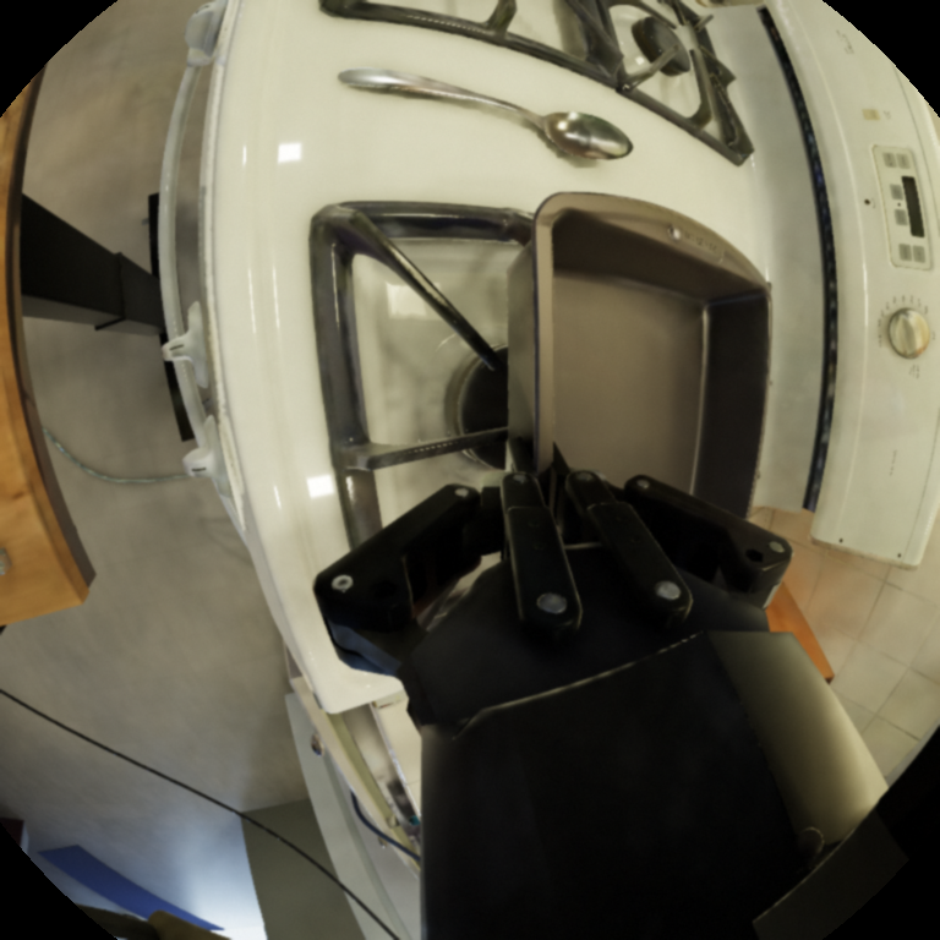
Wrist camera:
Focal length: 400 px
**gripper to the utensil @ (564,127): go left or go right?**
I'd say right.

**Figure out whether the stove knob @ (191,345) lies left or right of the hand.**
I'm going with left.

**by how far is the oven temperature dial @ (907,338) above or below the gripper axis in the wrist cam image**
Approximately 0.092 m up.

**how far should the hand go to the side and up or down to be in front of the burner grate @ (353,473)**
Correction is 0.083 m left and 0.019 m down.

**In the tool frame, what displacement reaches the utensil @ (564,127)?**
It's 0.044 m right, 0.189 m up and 0.129 m forward.

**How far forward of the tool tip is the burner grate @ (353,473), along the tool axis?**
About 0.025 m.

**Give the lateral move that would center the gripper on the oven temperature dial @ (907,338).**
From here, 0.419 m right.

